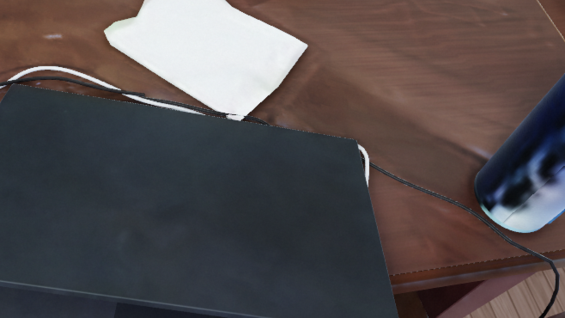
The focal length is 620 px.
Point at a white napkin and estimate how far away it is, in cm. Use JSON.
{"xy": [252, 67], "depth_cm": 63.9}
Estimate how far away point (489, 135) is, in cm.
64.7
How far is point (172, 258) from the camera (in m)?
0.424
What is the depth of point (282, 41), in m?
0.667
